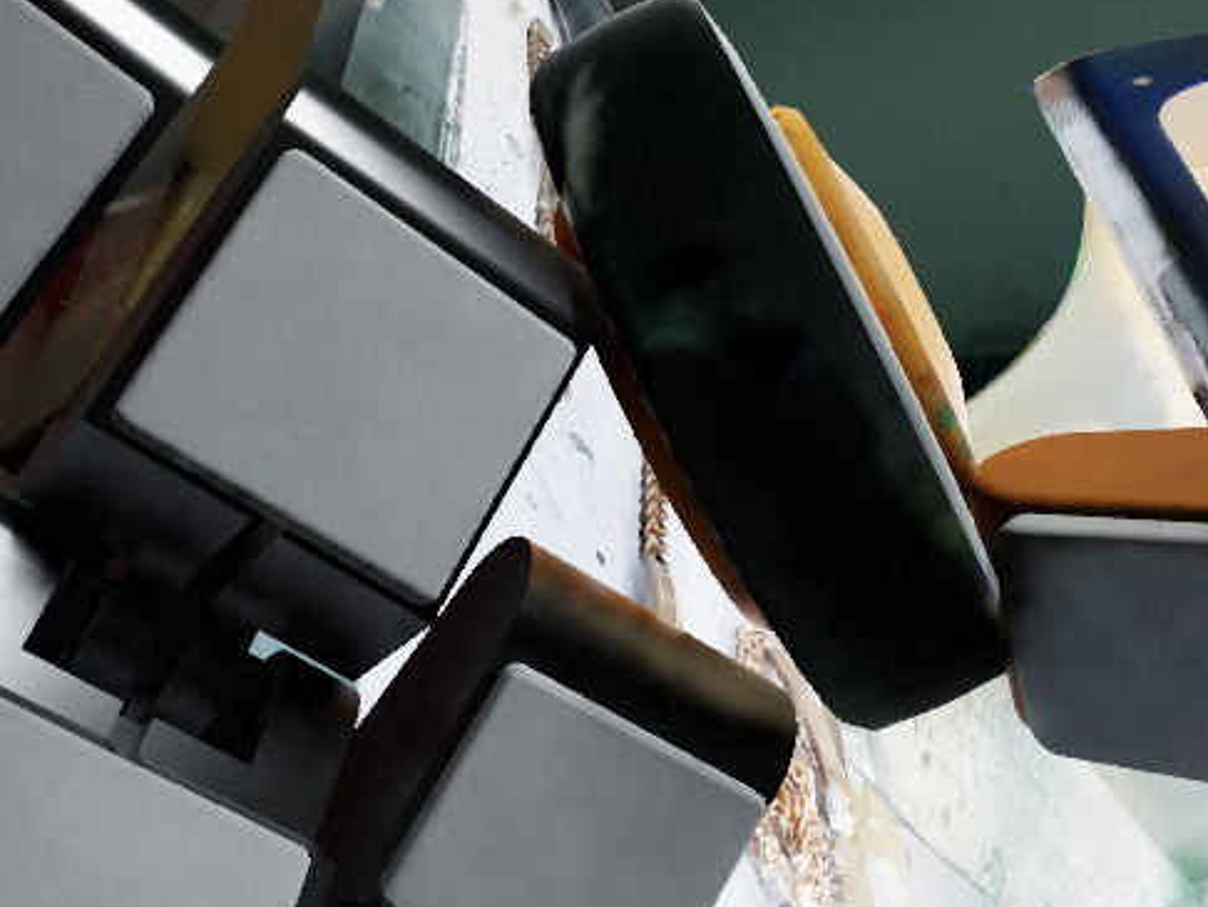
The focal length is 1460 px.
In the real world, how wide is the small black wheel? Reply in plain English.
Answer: To fit around the small black wheel, the fingers should spread 1.2 inches.
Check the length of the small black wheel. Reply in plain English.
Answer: The maximum extent of the small black wheel is roughly 2.6 inches.
